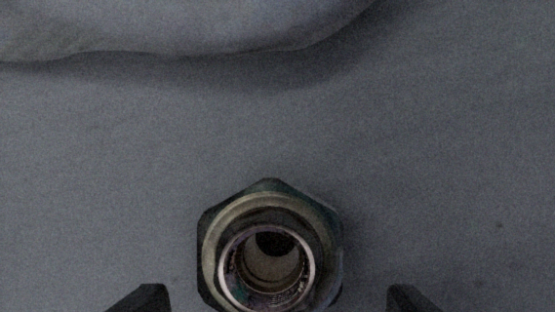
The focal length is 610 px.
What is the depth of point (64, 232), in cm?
20.2
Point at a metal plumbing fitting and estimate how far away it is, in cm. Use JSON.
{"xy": [235, 253], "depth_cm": 16.3}
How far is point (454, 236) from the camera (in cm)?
20.4
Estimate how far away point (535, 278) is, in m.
0.205
